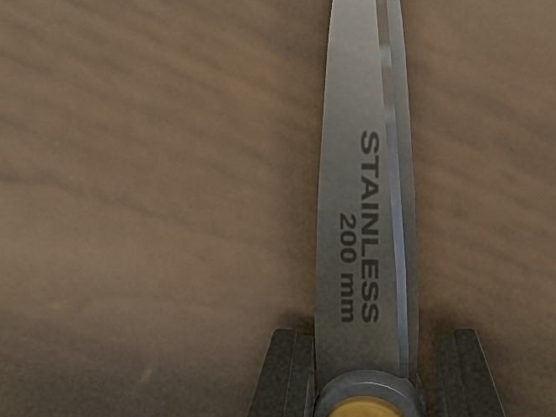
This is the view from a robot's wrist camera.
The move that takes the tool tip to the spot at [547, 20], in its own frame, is 3.0 centimeters to the right, 6.6 centimeters up and 1.3 centimeters forward.
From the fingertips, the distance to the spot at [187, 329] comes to 4.0 centimeters.
